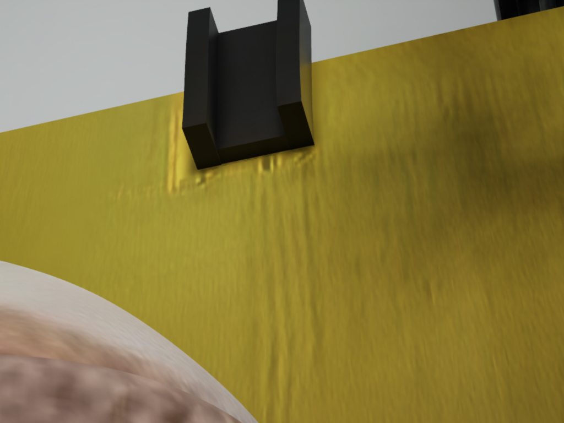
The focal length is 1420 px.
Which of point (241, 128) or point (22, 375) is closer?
point (22, 375)

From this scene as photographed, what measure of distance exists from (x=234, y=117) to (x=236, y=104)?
0.010 metres

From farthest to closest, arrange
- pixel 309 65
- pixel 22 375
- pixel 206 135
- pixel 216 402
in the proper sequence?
pixel 309 65 → pixel 206 135 → pixel 216 402 → pixel 22 375

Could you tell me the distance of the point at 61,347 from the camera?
375 millimetres

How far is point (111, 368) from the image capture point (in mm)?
379

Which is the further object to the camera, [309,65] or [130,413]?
[309,65]

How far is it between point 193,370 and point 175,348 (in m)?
0.013

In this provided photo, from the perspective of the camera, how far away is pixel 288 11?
675 millimetres

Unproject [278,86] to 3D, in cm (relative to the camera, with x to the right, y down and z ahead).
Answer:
(-0.2, -5.5, 62.7)

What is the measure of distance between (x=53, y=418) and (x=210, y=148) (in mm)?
278

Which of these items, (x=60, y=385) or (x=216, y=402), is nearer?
(x=60, y=385)

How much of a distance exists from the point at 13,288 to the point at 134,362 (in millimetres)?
41

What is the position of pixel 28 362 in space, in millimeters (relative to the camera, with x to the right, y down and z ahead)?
(-65, 39, 368)

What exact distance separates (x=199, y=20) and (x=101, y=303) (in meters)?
0.303

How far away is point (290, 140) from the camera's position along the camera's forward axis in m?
0.627

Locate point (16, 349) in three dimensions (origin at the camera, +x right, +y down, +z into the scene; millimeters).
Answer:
(-69, 36, 370)

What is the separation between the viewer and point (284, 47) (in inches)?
25.63

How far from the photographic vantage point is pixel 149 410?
378 millimetres

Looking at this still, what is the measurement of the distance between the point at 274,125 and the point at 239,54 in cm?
6.7

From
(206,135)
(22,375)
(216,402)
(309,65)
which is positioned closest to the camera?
(22,375)

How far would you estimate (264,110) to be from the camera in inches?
25.36

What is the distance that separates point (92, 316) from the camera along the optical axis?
15.53 inches

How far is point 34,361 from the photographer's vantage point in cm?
36.9
